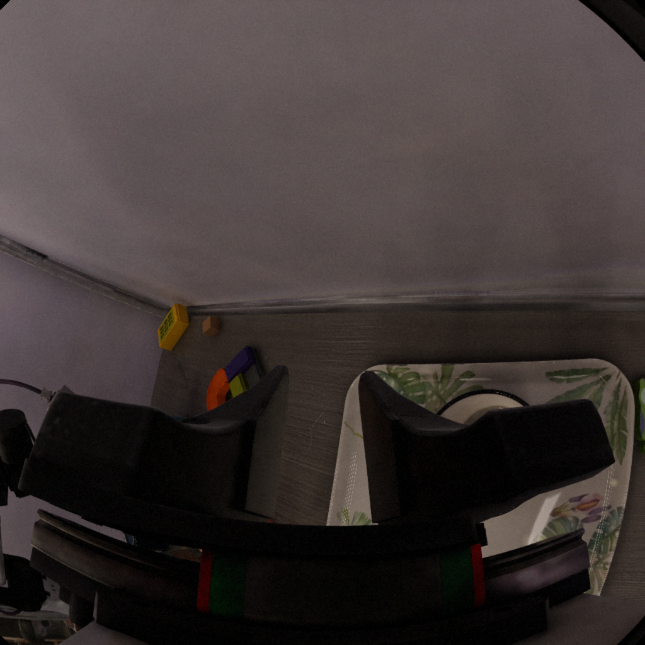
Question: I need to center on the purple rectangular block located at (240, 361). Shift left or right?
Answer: left

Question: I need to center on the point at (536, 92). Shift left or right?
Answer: right

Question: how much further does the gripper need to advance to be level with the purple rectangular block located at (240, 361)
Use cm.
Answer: 19.8

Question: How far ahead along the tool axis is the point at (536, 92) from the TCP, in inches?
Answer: 2.6

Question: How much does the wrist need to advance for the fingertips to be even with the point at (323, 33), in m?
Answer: 0.082

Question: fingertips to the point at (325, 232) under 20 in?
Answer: yes

